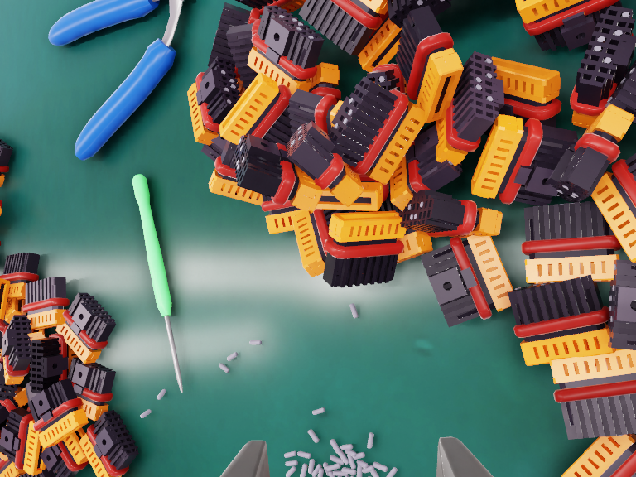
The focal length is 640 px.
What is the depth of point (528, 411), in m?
0.265
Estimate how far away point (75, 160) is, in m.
0.432
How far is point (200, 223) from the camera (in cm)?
36.8
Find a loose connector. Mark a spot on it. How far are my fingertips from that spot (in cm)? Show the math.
Where the fingertips would meet: pixel (352, 467), depth: about 10.9 cm
Loose connector: pixel (571, 331), depth: about 24.6 cm
Ahead = object depth - fingertip depth = 24.6 - 10.9 = 13.7 cm
Right of the fingertips: about 9.1 cm
Down from the fingertips: about -0.3 cm
Straight-line distance = sqrt(ahead^2 + right^2 + down^2) = sqrt(13.7^2 + 9.1^2 + (-0.3)^2) = 16.4 cm
